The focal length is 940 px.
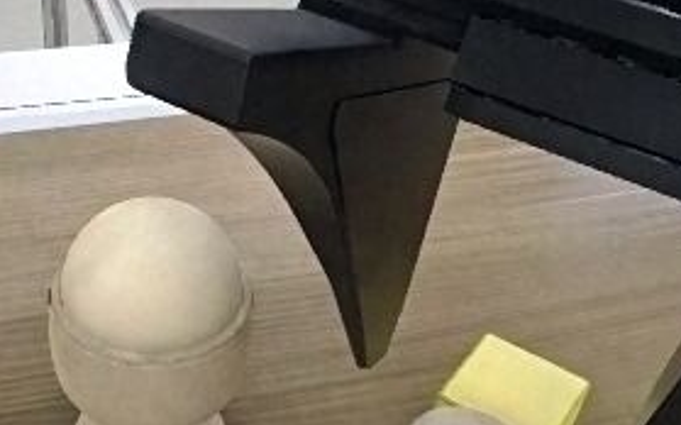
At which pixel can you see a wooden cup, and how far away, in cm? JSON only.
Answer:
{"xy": [154, 409], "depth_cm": 20.3}

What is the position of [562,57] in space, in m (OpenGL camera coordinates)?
(0.023, 0.016, -0.105)

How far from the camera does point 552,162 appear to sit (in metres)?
0.389

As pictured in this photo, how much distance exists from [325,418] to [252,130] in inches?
6.06

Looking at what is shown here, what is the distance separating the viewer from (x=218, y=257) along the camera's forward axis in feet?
0.667

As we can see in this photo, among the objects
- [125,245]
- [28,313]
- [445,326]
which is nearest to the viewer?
[125,245]

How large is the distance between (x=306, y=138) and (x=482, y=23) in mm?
42

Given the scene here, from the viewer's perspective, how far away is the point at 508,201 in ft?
1.190

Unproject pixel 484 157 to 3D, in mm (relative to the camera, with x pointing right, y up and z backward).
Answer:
(56, 21, -386)

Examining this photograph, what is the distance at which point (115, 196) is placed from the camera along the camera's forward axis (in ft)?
1.095

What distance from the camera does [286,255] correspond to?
0.320m

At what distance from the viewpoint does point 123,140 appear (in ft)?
1.193

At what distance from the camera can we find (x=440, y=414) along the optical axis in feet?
0.757

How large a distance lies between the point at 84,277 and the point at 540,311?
0.550 ft

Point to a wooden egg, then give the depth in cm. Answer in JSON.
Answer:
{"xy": [174, 282], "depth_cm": 19.5}

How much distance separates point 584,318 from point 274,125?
207 mm

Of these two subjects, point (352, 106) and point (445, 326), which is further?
point (445, 326)

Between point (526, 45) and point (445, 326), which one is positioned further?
point (445, 326)

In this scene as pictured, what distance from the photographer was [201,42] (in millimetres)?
122
